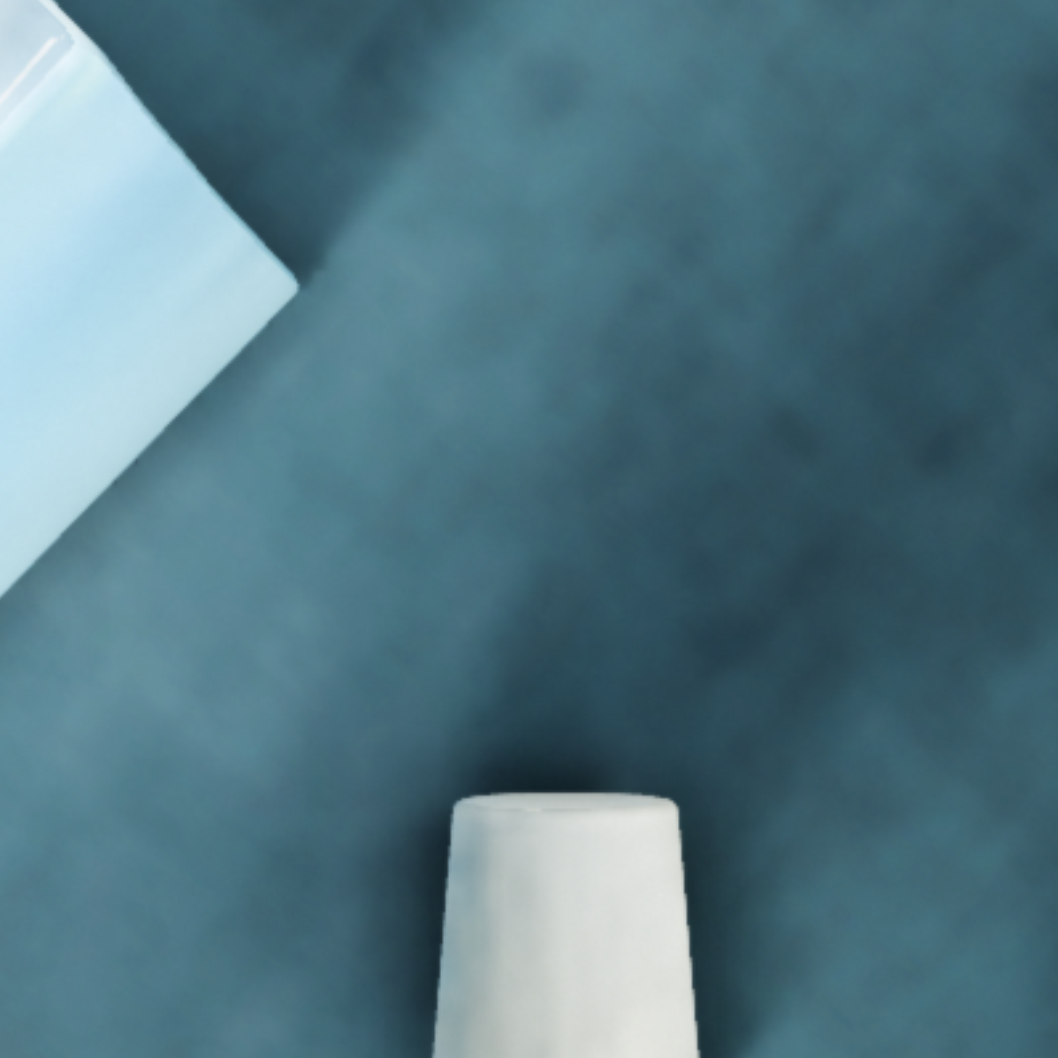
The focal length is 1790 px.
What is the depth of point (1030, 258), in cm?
13.1
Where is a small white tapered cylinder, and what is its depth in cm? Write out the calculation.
Position in the image: (600, 1043)
Edges: (438, 1006), (694, 1006)
Apparent span = 694 - 438 = 256 px
Physical span: about 1.8 cm
Depth = focal length * physical span / apparent span = 1790 * 1.8 / 256 = 12.6 cm
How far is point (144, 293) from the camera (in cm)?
9.3
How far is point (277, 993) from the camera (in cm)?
13.8
